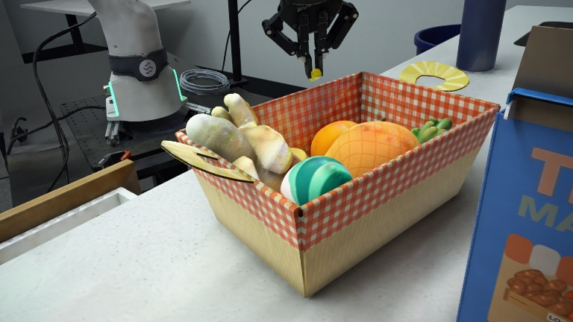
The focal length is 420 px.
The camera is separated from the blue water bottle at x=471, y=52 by 81.2 cm.
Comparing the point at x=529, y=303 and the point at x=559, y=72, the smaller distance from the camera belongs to the point at x=559, y=72.
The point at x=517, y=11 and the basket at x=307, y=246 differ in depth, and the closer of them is the basket at x=307, y=246.
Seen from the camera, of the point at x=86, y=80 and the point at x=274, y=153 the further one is the point at x=86, y=80.
